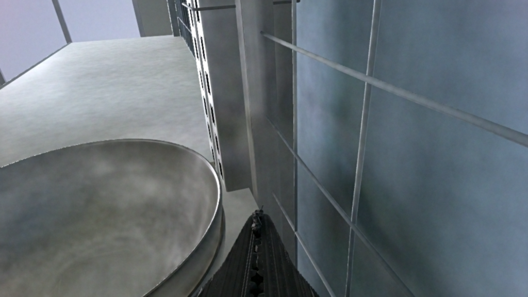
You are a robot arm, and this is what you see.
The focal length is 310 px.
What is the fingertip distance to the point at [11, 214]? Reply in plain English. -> The point at [11, 214] is located 13.6 centimetres from the end effector's fingertips.
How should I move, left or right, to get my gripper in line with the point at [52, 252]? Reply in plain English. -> Relative to my fingers, the point at [52, 252] is on my left.
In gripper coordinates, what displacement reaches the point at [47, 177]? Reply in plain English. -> The fingertips will meet the point at [47, 177] after a gripper-frame move of 11.8 centimetres left, 2.2 centimetres down and 5.8 centimetres forward.
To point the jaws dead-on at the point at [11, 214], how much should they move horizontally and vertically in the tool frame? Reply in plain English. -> The alignment correction needed for the point at [11, 214] in the end effector's frame is 12.7 centimetres left and 3.0 centimetres down.
